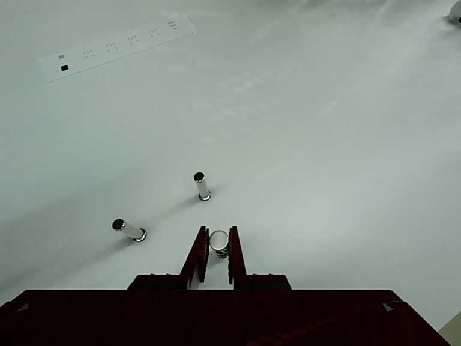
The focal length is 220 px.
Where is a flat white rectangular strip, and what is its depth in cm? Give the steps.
Pixel: (77, 61)
Edges: (37, 72), (190, 21)
Span in the image = √((190 - 37)² + (72 - 21)²) = 161 px
True span ≈ 29.5 cm
Distance from the camera = focal length · true span / span in the image = 220 · 29.5 / 161 = 40.3 cm
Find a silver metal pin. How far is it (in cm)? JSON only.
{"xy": [219, 242], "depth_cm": 18.1}
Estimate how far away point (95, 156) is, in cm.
32.0
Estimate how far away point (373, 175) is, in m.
0.307
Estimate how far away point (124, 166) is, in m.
0.313
